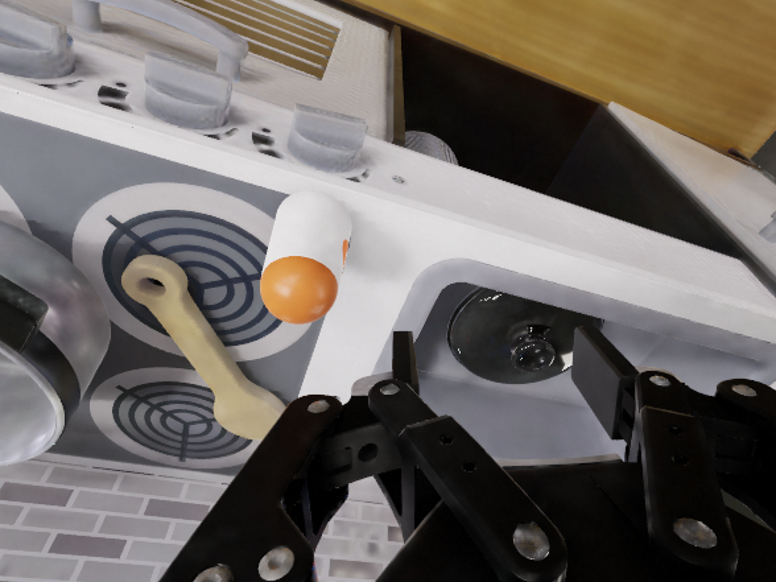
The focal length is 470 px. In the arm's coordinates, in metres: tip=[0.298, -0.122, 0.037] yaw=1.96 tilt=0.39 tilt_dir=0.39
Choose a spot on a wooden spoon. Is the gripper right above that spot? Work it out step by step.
Wooden spoon: pixel (238, 401)
Spot straight below the gripper: (467, 240)
Gap right in the image ≈ -0.134 m
Gap up in the image ≈ -0.107 m
Image right, in the arm's axes = (cos(yaw), sin(yaw)) = (cos(1.96), sin(1.96)) = (-0.379, 0.925)
Image up, in the arm's axes = (-sin(yaw), cos(yaw)) = (-0.925, -0.379)
Move = gap right × image right + gap up × image up = -0.134 × (-0.379, 0.925) + (-0.107) × (-0.925, -0.379) = (0.150, -0.083) m
Goal = tip + move = (0.298, -0.122) + (0.150, -0.083) = (0.448, -0.205) m
Length of the move = √(0.150² + (-0.083)²) = 0.171 m
Lined up (within 0.02 m)? 0.171 ≥ 0.02, so no
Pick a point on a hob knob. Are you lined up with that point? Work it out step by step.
Hob knob: pixel (201, 90)
Spot straight below the gripper: (467, 240)
Gap right in the image ≈ -0.127 m
Gap up in the image ≈ 0.056 m
Image right, in the arm's axes = (cos(yaw), sin(yaw)) = (cos(1.96), sin(1.96)) = (-0.379, 0.925)
Image up, in the arm's axes = (-sin(yaw), cos(yaw)) = (-0.925, -0.379)
Move = gap right × image right + gap up × image up = -0.127 × (-0.379, 0.925) + 0.056 × (-0.925, -0.379) = (-0.004, -0.139) m
Goal = tip + move = (0.298, -0.122) + (-0.004, -0.139) = (0.294, -0.261) m
Length of the move = √((-0.004)² + (-0.139)²) = 0.139 m
Lined up (within 0.02 m)? 0.139 ≥ 0.02, so no
